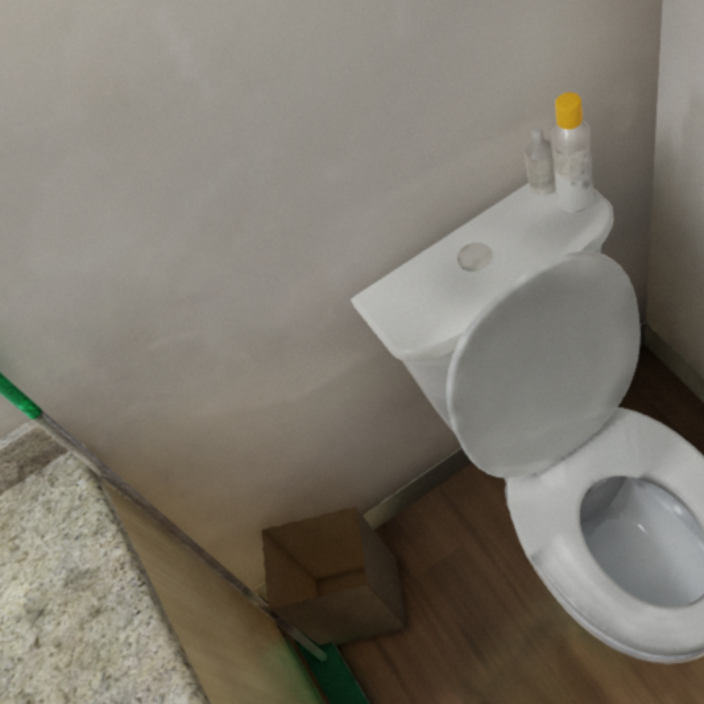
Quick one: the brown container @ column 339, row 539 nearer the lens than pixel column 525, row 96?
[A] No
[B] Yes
[A]
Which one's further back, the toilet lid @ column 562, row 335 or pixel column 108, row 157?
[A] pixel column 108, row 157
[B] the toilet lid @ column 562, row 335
[B]
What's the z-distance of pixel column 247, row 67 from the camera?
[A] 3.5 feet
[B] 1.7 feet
[A]
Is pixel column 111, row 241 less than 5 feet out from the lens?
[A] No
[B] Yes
[B]
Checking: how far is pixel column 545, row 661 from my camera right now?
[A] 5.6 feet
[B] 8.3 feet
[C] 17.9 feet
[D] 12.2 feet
[A]
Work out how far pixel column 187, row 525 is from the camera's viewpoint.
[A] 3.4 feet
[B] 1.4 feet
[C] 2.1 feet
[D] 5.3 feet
[D]
